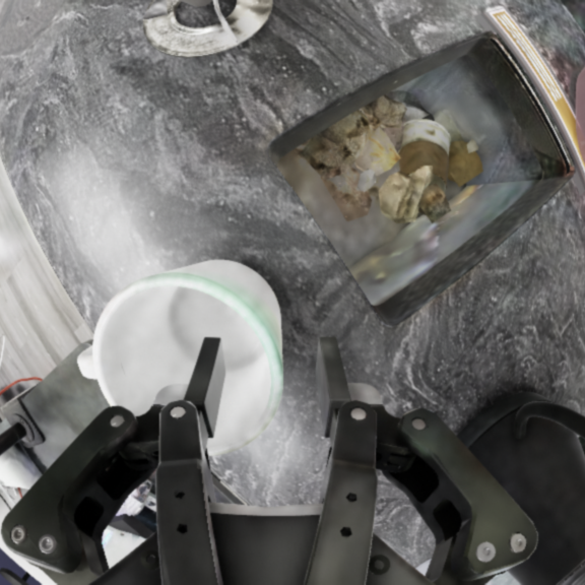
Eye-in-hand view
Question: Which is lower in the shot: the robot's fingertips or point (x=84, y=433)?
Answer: Point (x=84, y=433).

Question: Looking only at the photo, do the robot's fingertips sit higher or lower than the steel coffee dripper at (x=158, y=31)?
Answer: Lower.

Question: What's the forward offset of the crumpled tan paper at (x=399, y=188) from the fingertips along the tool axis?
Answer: 0.263 metres.

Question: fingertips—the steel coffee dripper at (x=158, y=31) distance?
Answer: 0.238 metres.

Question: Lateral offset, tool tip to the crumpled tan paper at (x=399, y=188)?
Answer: 0.156 metres right.

